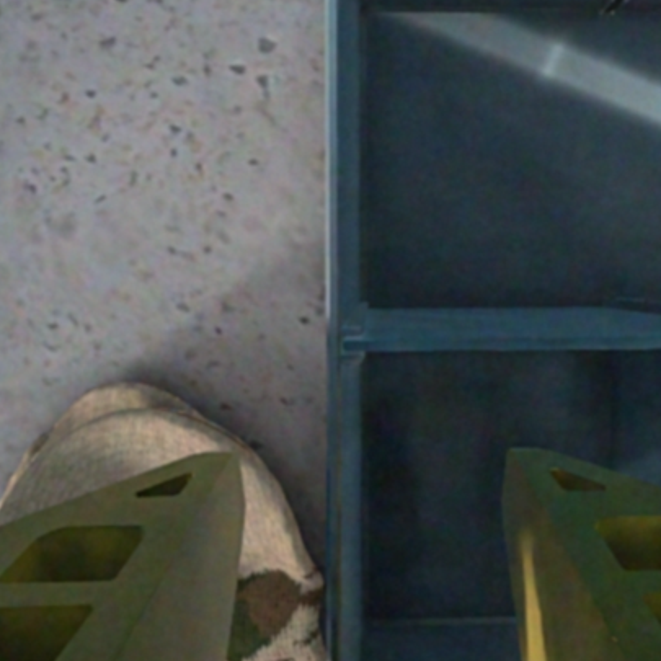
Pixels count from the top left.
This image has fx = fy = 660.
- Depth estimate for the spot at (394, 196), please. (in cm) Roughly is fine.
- about 16 centimetres
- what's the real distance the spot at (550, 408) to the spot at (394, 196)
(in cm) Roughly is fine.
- about 6 centimetres
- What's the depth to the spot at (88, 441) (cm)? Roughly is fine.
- about 15 centimetres
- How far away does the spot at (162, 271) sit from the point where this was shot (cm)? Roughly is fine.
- about 16 centimetres
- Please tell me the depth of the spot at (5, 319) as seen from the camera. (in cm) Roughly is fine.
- about 17 centimetres
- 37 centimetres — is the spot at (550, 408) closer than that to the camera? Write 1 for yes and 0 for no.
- 1
